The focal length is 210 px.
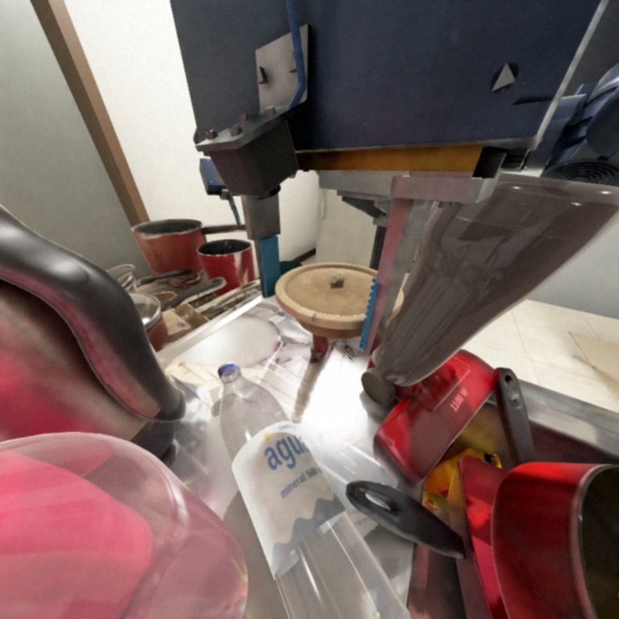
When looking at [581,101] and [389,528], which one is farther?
[581,101]

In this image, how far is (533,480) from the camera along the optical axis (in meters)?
0.190

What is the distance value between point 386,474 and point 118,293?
0.306 meters

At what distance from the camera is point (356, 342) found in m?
0.397

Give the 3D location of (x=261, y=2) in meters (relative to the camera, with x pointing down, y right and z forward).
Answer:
(-0.107, -0.017, 0.072)

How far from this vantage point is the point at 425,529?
18.5 centimetres

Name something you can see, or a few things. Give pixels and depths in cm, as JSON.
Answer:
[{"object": "black handled pan", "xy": [418, 525], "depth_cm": 18.3}, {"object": "saucepan", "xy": [156, 330], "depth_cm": 41.3}]

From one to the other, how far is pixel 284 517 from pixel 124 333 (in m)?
0.181

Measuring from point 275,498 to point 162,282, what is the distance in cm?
85.0

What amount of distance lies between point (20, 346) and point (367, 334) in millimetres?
216

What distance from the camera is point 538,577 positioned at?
149 mm

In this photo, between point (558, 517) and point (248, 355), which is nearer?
point (558, 517)

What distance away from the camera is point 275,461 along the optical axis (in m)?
0.176

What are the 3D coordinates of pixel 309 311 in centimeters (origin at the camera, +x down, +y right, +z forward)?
(0.1, 0.0, 13.0)

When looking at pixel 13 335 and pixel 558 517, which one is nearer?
pixel 13 335

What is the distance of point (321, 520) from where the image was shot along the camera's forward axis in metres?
0.149

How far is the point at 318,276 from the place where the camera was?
17.7 centimetres

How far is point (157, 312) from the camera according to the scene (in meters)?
0.415
